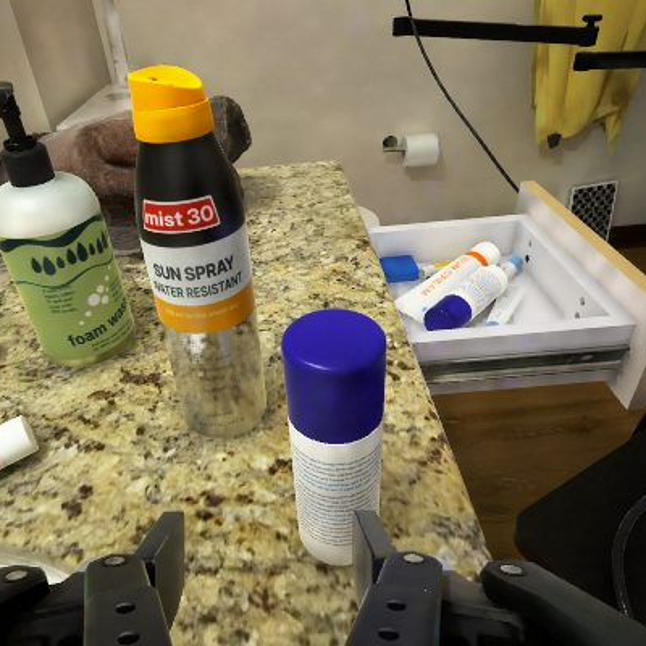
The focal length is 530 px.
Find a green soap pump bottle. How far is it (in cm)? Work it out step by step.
Location: (50, 273)
Opposite edges: (35, 185), (89, 366)
Size in pixels = √((89 − 35)² + (366 − 185)²) = 189 px
Actual size ≈ 12.6 cm
Depth = focal length × actual size / size in pixels = 530 × 12.6 / 189 = 35.3 cm
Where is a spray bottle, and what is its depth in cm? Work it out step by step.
Location: (217, 394)
Opposite edges: (160, 66), (234, 435)
Size in pixels = √((234 − 160)² + (435 − 66)²) = 376 px
Actual size ≈ 19.2 cm
Depth = focal length × actual size / size in pixels = 530 × 19.2 / 376 = 27.1 cm
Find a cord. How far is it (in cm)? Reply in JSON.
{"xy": [619, 553], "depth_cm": 33.2}
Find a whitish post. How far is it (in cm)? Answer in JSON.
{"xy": [118, 50], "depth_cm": 133.1}
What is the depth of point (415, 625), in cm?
7.9
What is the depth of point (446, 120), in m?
1.759
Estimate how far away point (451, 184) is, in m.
1.890
